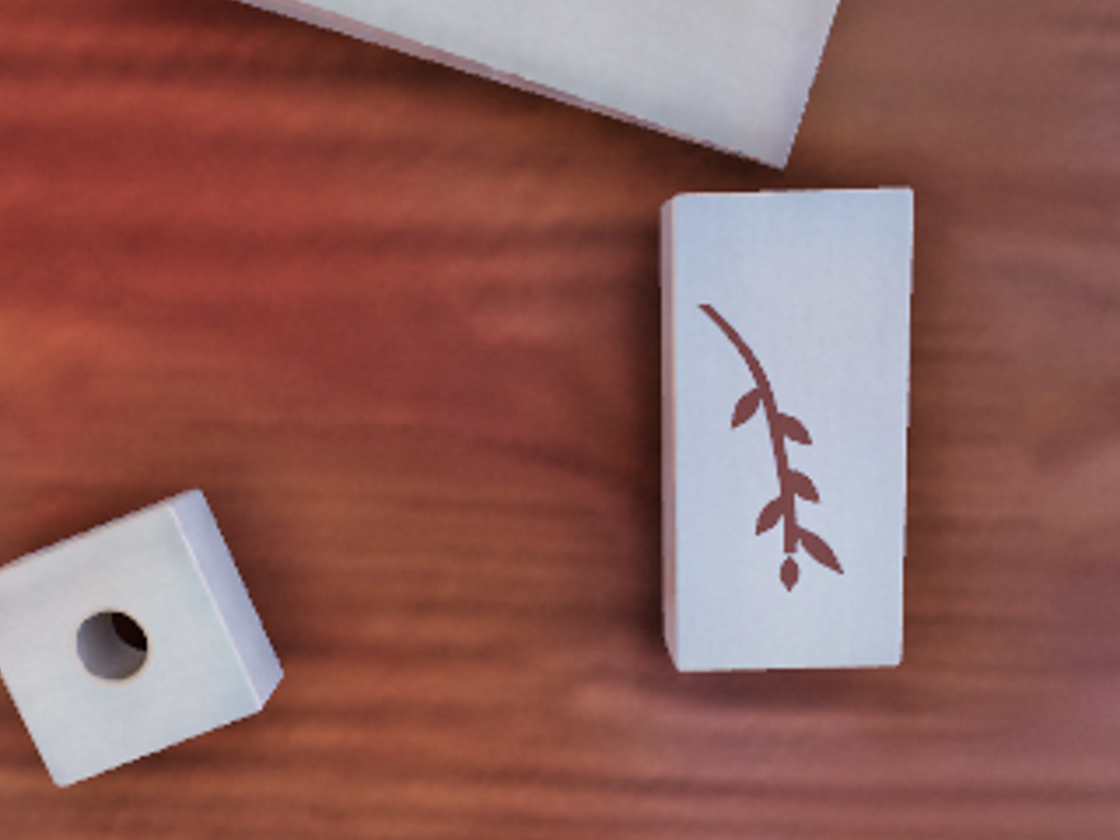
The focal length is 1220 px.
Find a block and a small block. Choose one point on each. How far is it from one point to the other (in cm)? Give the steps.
Block: pixel (817, 320), depth ≈ 15.2 cm
Small block: pixel (113, 719), depth ≈ 16.2 cm
Difference in the image plane ≈ 10.4 cm
Depth difference = 16.2 - 15.2 = 1.0 cm
Total distance = √(difference in the image plane² + depth difference²) = √(10.4² + 1.0²) = 10.4 cm
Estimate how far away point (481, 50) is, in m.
0.152
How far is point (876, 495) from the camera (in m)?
0.156
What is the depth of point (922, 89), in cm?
16.2
